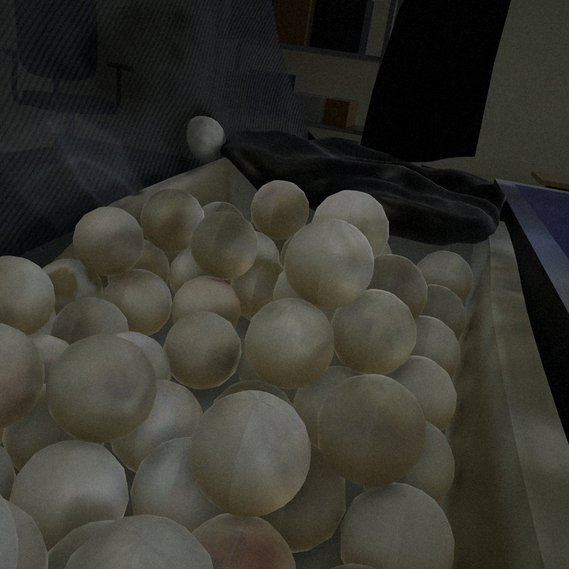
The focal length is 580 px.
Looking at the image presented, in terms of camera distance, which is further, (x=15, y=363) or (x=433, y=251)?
(x=433, y=251)

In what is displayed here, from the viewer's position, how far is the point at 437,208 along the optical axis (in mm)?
393

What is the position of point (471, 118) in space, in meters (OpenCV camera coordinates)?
(0.181, -0.161, 0.563)

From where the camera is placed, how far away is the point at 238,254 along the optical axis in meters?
0.319

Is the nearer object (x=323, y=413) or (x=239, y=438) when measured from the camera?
(x=239, y=438)

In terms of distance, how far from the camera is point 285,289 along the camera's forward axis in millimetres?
277

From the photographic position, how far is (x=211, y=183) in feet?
1.486

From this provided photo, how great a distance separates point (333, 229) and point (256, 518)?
0.381ft

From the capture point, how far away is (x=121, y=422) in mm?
201

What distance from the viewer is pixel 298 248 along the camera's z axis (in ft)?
0.796

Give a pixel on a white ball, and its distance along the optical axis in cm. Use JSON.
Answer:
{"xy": [271, 450], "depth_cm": 17.2}

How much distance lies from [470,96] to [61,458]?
0.507 m

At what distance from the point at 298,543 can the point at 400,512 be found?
38 millimetres

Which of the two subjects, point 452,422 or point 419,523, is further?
point 452,422

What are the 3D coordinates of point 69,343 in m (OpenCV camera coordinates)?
(-0.104, 0.028, 0.280)

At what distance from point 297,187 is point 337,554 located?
0.230m

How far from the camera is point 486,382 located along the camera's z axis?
0.226m

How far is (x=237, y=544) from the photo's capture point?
170 mm
